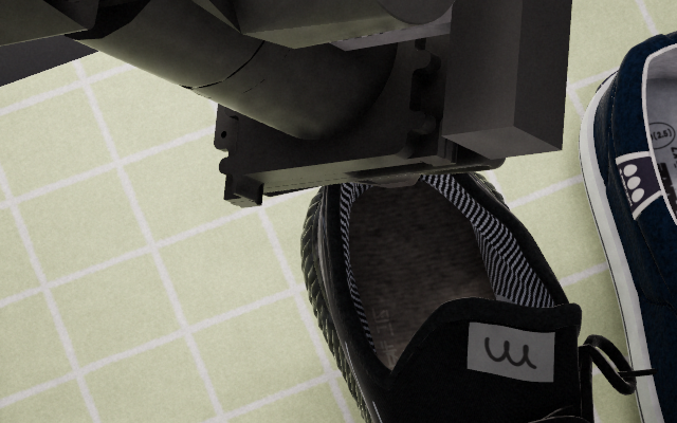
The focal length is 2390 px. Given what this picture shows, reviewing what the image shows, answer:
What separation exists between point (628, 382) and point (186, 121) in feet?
0.860

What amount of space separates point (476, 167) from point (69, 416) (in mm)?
276

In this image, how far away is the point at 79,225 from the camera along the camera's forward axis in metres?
0.994

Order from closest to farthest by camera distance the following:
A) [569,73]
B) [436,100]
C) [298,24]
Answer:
1. [298,24]
2. [436,100]
3. [569,73]

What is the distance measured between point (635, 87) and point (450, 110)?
275 millimetres

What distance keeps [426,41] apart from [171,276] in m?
0.269

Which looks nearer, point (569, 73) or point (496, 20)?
point (496, 20)

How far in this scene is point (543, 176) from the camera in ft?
3.313

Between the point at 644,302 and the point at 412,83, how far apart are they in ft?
0.836

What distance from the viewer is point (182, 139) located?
1009 mm

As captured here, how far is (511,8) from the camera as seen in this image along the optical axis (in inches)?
26.95

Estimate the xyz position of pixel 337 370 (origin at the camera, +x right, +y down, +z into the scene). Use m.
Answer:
(0.000, 0.065, 0.979)

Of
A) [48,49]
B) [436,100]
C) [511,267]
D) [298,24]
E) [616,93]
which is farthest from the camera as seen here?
[48,49]

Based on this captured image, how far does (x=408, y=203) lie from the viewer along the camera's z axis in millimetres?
910

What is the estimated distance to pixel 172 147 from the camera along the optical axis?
1.008 m

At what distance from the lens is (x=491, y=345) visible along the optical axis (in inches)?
31.89

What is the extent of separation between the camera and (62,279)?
986 millimetres

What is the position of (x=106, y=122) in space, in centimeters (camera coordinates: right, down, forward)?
(-9.8, -3.8, 101.0)

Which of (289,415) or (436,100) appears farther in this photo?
(289,415)

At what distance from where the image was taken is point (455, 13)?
0.697 meters

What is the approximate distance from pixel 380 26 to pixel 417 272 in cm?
25.9

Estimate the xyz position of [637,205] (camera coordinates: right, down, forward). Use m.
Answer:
(0.118, -0.002, 0.947)

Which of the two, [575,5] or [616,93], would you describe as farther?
[575,5]
